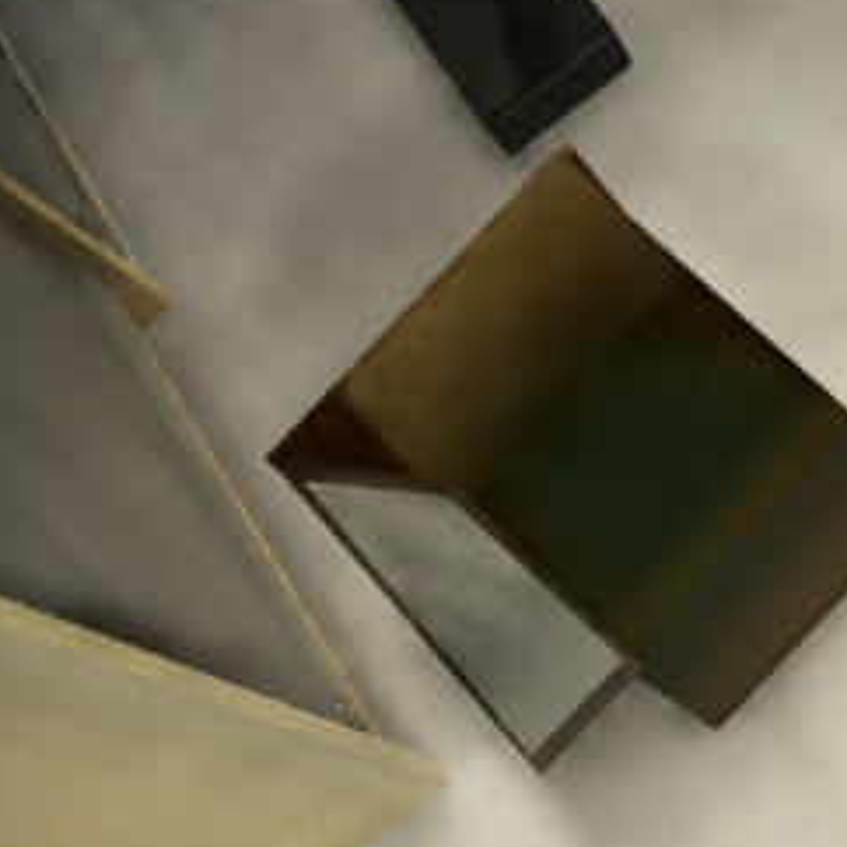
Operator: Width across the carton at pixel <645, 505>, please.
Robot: Roughly 196 millimetres.
